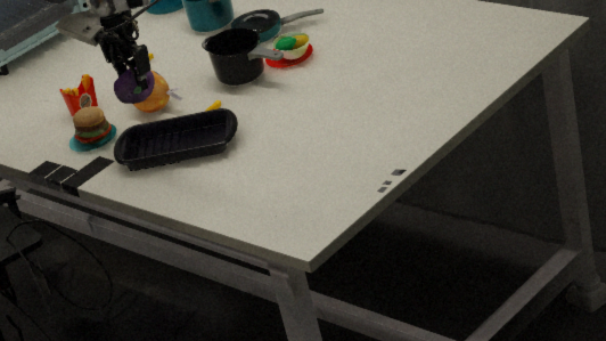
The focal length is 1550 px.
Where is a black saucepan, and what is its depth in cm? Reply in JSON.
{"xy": [229, 45], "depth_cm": 335.8}
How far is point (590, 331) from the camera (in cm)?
360.2
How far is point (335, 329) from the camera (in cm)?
383.6
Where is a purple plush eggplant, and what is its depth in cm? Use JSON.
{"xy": [125, 89], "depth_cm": 307.4}
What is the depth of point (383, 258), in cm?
403.7
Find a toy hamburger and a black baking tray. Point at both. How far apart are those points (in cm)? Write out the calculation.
Toy hamburger: at (96, 127), depth ~ 320.8 cm
Black baking tray: at (170, 141), depth ~ 316.7 cm
Gap across the image ~ 15.9 cm
Depth gap = 320.8 - 316.7 = 4.1 cm
Total distance = sqrt(gap across the image**2 + depth gap**2) = sqrt(15.9**2 + 4.1**2) = 16.4 cm
